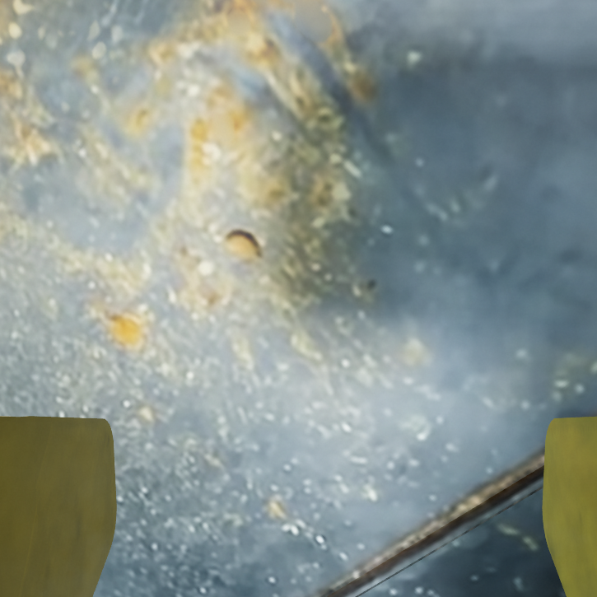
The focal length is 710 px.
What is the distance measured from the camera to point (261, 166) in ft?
0.537

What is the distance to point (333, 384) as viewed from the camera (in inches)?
6.91

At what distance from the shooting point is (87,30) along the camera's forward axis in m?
0.168

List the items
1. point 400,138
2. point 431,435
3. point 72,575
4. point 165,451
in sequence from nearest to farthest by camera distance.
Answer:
point 72,575
point 400,138
point 431,435
point 165,451

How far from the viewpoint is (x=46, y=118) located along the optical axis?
0.179 meters

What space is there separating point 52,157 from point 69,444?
0.126 m

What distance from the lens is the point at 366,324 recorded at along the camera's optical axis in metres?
0.167

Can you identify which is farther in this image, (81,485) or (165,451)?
(165,451)

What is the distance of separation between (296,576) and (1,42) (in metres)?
0.159

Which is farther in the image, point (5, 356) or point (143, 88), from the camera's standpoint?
point (5, 356)

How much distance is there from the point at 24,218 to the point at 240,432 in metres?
0.080

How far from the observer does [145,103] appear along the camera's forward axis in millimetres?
169

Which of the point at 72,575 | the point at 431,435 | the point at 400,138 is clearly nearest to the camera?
the point at 72,575

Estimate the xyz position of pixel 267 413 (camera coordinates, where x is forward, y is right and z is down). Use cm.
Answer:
(18.5, -0.8, 2.9)

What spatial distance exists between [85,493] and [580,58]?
0.382 feet

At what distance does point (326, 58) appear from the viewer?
150mm

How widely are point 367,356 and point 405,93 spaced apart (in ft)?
0.202

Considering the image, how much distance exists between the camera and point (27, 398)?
0.695 feet

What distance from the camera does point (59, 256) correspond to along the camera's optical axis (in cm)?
19.2

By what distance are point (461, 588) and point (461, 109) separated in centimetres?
11.8

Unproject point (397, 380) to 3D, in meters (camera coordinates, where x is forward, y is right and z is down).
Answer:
(0.169, 0.024, 0.019)

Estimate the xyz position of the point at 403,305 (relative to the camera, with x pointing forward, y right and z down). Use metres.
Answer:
(0.163, 0.024, 0.001)

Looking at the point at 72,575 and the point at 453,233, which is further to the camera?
the point at 453,233
